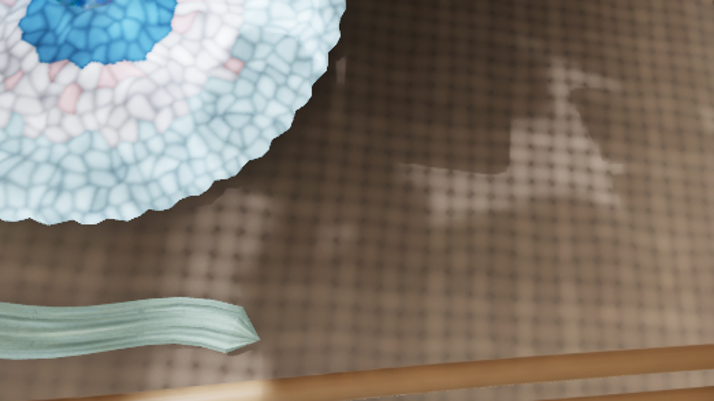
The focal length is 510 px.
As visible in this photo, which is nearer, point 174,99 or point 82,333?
point 82,333

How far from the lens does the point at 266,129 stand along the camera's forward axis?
0.20 m

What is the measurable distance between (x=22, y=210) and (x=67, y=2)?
0.08 m

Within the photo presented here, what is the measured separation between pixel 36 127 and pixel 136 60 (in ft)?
0.14

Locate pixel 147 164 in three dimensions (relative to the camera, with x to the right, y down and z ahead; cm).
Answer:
(-7.7, -1.3, 19.1)

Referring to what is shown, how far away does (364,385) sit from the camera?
184 millimetres

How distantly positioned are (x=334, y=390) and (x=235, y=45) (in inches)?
5.39

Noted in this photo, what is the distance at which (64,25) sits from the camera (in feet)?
0.66

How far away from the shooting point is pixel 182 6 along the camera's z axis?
0.686 feet

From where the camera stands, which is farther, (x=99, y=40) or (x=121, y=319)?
(x=99, y=40)

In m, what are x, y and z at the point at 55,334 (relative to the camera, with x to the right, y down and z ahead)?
(-0.100, 0.044, 0.176)

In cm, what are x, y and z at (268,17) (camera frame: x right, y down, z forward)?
(-3.6, -7.6, 21.1)

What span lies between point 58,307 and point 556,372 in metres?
0.18

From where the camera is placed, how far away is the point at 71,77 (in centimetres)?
19.6

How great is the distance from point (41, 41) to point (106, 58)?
2.5 centimetres

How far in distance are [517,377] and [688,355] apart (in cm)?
7.2

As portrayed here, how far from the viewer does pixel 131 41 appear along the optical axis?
0.20 meters

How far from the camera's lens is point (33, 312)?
0.587ft

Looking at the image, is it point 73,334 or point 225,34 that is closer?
point 73,334

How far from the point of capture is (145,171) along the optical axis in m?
0.19

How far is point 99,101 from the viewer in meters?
0.20
